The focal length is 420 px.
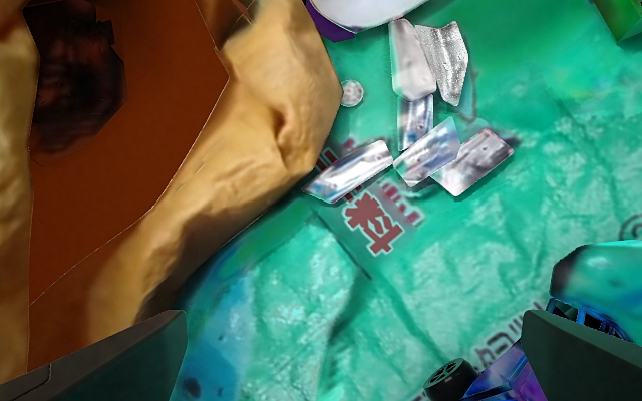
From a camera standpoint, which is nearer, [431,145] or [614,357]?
[614,357]

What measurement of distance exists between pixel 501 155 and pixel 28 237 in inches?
9.41

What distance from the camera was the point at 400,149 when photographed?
0.260m

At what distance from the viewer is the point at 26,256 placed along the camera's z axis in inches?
6.50

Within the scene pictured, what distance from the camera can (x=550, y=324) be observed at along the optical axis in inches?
3.68

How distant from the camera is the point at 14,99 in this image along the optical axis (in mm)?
146

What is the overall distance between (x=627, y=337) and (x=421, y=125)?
15.0 centimetres

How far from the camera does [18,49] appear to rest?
147mm

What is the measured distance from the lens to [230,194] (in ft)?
0.714

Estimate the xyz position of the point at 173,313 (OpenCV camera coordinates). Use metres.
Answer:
(-0.036, 0.028, 0.102)

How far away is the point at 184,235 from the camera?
0.220 m

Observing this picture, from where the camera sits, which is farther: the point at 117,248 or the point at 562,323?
the point at 117,248

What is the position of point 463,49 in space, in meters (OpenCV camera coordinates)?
(0.089, -0.094, 0.260)

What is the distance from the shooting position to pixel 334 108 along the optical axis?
0.811ft

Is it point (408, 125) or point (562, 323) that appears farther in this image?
point (408, 125)

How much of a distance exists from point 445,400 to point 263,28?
0.221 m

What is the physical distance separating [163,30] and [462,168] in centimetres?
22.4
